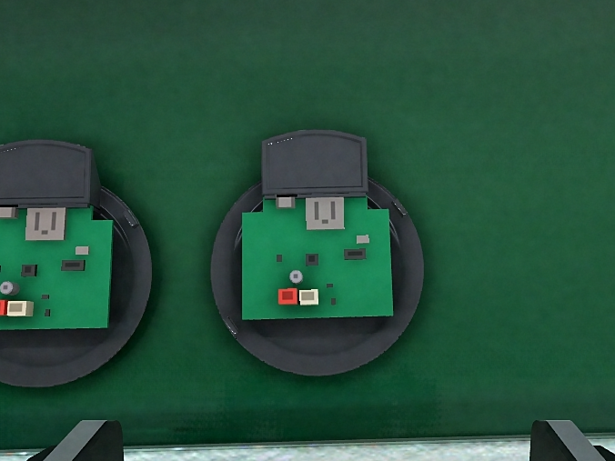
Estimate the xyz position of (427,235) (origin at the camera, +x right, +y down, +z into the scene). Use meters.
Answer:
(0.052, 0.003, 0.253)

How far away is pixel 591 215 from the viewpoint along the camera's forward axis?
251 mm

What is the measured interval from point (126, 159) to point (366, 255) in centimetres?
11.6

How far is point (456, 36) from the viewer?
0.886 feet

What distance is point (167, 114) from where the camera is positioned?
0.882 feet

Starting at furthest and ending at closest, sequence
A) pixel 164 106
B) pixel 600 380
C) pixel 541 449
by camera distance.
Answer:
pixel 164 106 → pixel 600 380 → pixel 541 449

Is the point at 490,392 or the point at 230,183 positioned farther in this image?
the point at 230,183

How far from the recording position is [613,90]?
262 mm

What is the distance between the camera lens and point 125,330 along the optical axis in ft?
0.80

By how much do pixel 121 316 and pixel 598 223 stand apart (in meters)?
0.21

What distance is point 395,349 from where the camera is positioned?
24.5cm

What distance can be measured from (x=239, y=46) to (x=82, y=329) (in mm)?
143

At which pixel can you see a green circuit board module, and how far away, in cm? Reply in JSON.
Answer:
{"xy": [36, 242], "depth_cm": 24.5}

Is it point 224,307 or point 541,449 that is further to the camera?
point 224,307

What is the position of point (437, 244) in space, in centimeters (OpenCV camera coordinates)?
(5.7, 0.6, 25.2)

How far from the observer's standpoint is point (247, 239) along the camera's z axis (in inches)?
9.48

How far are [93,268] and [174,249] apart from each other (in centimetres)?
3.4

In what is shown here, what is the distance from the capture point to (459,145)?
0.26 m
